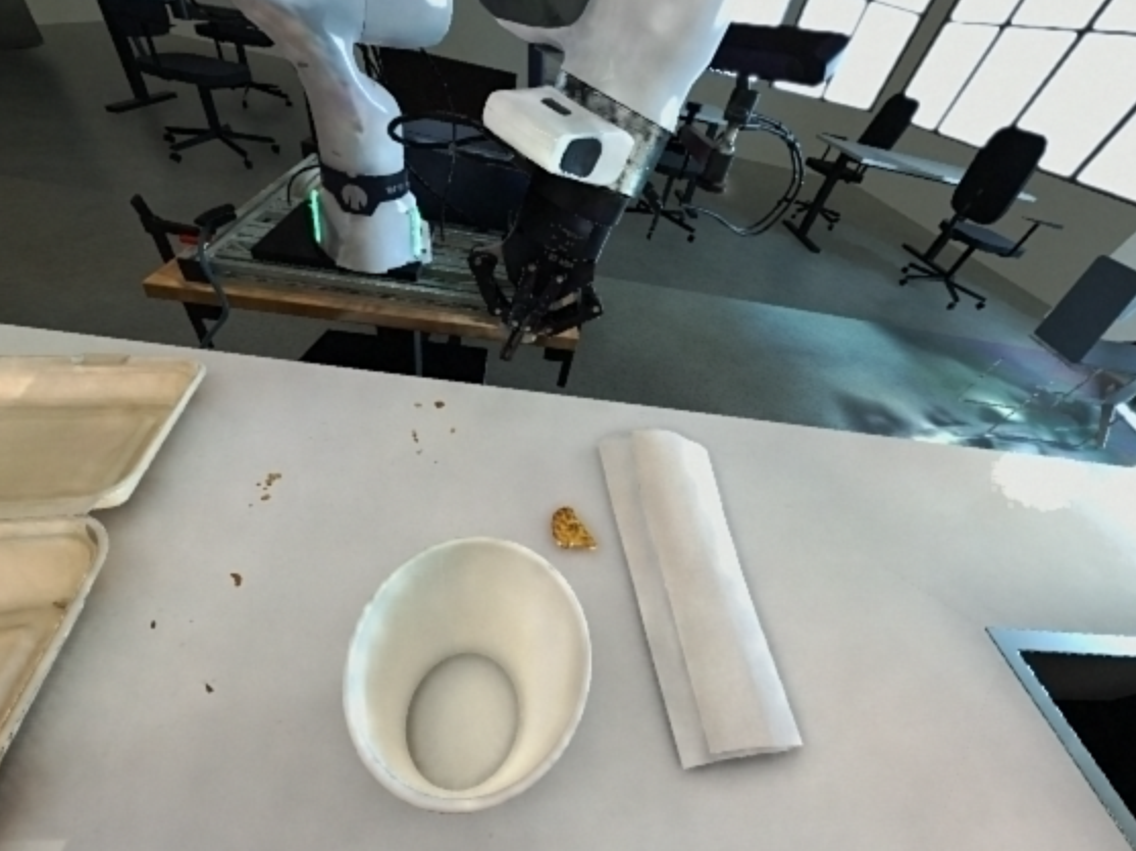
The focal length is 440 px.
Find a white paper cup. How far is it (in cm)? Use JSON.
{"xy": [478, 717], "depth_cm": 23.2}
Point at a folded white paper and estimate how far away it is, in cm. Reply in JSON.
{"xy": [688, 560], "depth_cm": 31.4}
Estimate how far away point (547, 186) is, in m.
0.312
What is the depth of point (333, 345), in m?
1.315
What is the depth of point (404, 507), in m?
0.323
